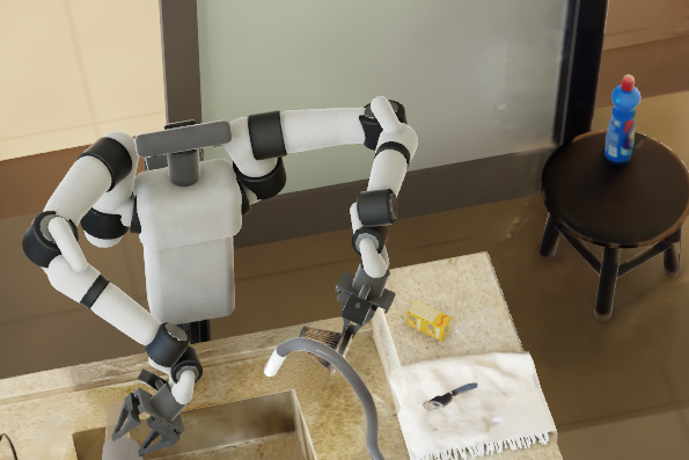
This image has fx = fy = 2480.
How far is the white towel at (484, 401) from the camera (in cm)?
456.7
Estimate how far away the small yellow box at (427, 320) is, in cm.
459.1
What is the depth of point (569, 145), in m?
6.052
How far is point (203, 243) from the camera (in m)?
4.786
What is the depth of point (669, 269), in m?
6.144
